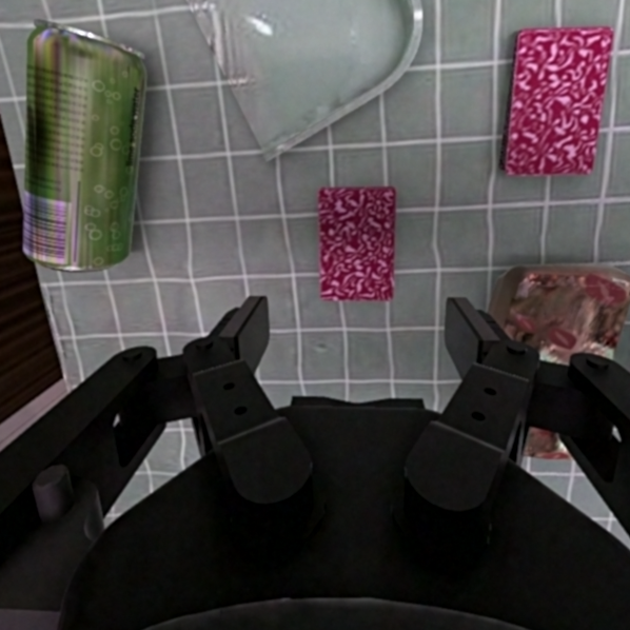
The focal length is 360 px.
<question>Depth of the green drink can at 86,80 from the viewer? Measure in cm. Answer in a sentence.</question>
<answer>The estimated depth of the green drink can at 86,80 from the camera is 18.3 cm.</answer>
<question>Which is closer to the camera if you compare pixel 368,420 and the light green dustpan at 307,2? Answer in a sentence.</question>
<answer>Between pixel 368,420 and the light green dustpan at 307,2, the one more in the foreground is pixel 368,420.</answer>
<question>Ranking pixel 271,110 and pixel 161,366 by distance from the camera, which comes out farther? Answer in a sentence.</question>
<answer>Measured from the camera, the farther of pixel 271,110 and pixel 161,366 is pixel 271,110.</answer>
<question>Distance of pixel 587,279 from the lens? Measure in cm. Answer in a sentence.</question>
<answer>The distance between the lens and pixel 587,279 is 22.3 cm.</answer>
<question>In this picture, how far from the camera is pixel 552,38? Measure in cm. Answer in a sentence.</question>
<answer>From the lens, pixel 552,38 is about 17.7 cm away.</answer>
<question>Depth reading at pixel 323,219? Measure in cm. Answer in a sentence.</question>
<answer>The z-distance from the camera to pixel 323,219 is 25.5 cm.</answer>
